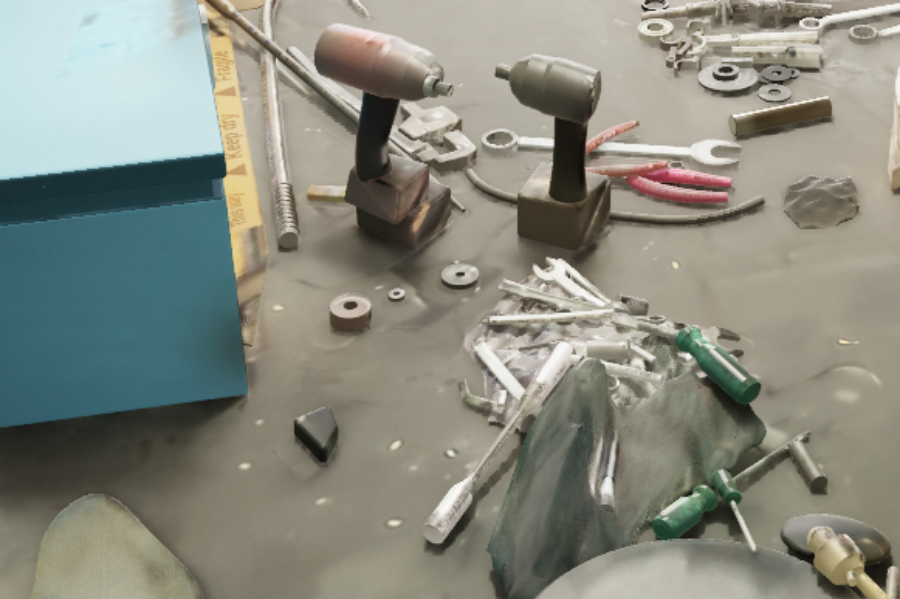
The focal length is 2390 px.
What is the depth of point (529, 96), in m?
3.013
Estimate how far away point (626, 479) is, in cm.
271.2
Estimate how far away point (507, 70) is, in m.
3.037
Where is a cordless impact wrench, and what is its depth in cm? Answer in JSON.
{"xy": [397, 203], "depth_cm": 309.7}
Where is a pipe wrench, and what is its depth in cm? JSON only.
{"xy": [419, 147], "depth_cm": 330.9}
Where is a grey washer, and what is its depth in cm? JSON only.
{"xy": [467, 280], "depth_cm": 306.4}
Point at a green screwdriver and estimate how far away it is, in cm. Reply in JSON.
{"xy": [663, 528], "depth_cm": 263.6}
